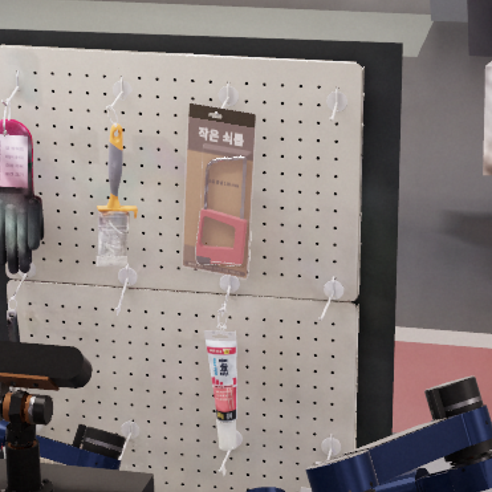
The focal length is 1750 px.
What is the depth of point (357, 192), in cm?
281.1
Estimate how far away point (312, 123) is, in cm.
278.0
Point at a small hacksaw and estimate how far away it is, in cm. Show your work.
Pixel: (220, 216)
Edges: (214, 273), (222, 109)
Size in the image = √((222 - 214)² + (273 - 109)²) = 164 px
Physical size ≈ 27.3 cm
Distance = focal length · physical size / size in the image = 1750 · 27.3 / 164 = 291.3 cm
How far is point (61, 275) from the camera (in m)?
2.95
